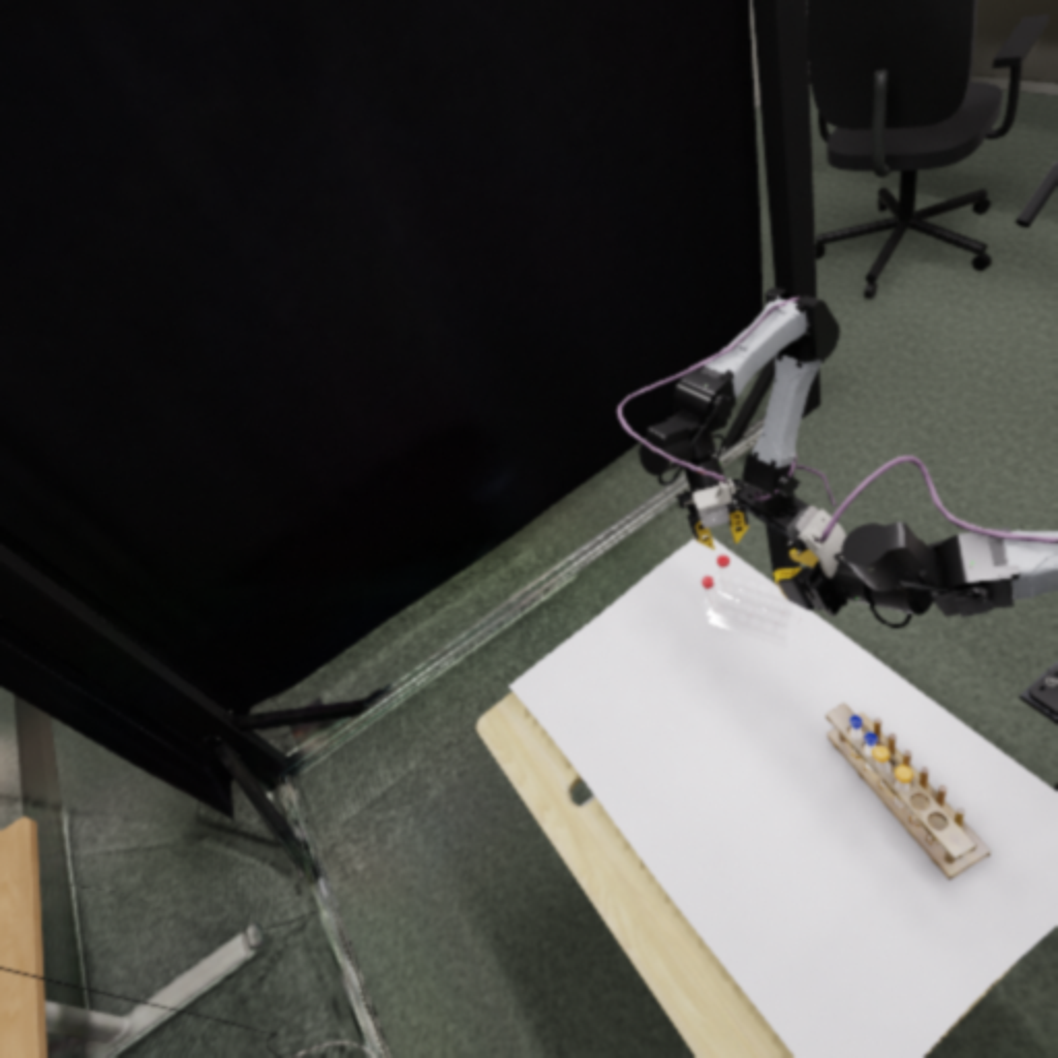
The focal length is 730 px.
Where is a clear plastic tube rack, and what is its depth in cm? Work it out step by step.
Location: (751, 614)
Endpoints: (745, 634), (763, 580)
Span in the image = sqrt((763 - 745)^2 + (634 - 580)^2) = 57 px
Real span: about 10.4 cm
Distance from the camera = focal length * real span / span in the image = 730 * 10.4 / 57 = 133.2 cm
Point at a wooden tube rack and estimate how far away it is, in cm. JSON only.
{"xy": [959, 846], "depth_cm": 91.7}
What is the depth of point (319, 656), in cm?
222.4
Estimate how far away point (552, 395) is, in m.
2.089
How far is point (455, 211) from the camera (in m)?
1.631
